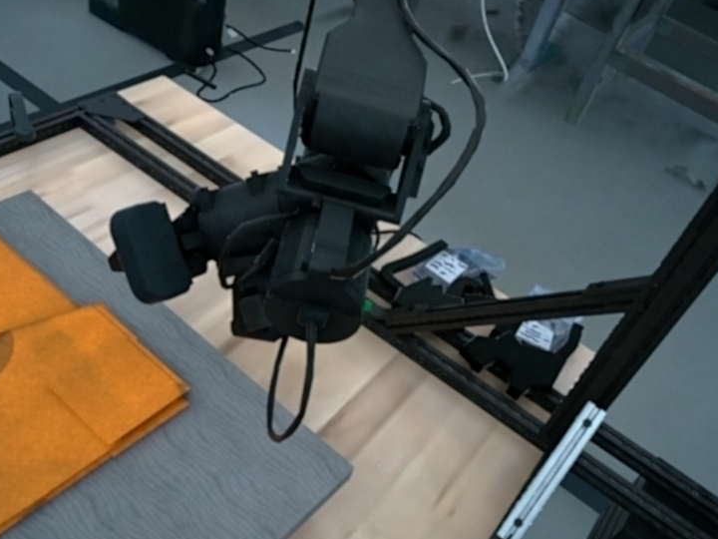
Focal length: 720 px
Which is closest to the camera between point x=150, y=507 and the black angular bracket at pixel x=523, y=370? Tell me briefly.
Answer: Point x=150, y=507, it seems.
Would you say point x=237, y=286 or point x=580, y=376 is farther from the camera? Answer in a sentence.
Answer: It's point x=580, y=376.
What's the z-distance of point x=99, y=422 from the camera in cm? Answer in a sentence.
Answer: Point x=99, y=422 sits about 56.7 centimetres away.
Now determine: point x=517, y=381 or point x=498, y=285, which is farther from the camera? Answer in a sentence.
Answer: That's point x=498, y=285.
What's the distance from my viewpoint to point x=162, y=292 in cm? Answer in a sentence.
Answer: The camera is 44.5 centimetres from point x=162, y=292.
